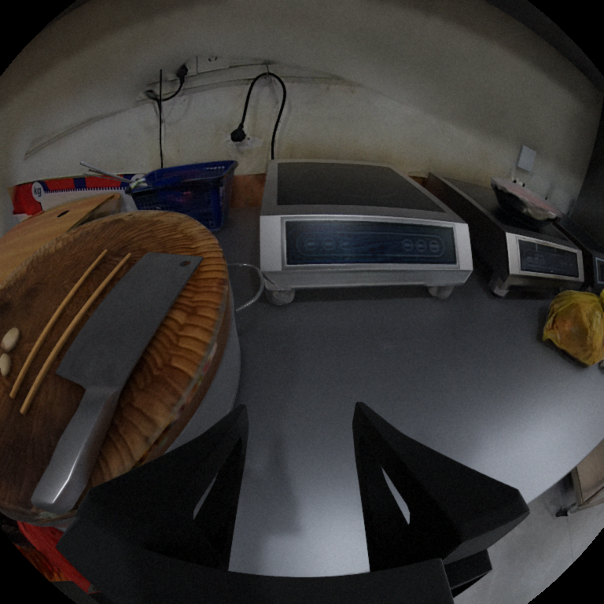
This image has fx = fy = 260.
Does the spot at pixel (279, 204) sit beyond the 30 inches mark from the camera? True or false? false
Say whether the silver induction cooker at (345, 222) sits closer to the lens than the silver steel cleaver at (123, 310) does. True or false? false
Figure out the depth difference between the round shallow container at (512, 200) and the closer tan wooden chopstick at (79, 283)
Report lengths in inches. 6.5 inches
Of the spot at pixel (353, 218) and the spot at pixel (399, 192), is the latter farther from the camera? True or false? true
